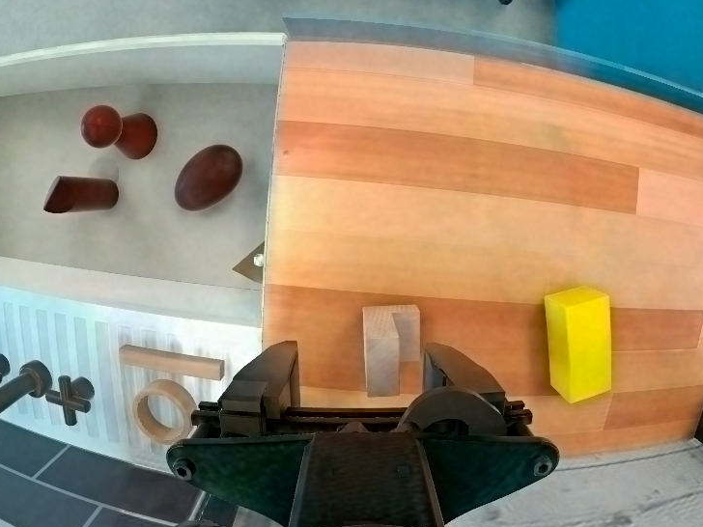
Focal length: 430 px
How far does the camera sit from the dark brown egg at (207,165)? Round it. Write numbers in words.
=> twenty-eight centimetres
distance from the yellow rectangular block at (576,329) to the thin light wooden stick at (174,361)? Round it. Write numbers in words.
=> twenty-three centimetres
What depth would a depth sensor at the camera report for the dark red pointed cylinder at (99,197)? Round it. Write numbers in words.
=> twenty-nine centimetres
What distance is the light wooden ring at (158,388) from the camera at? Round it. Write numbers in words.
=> twenty-three centimetres
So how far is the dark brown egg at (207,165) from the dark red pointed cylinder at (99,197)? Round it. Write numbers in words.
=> ten centimetres
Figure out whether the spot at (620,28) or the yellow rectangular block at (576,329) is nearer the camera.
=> the yellow rectangular block at (576,329)
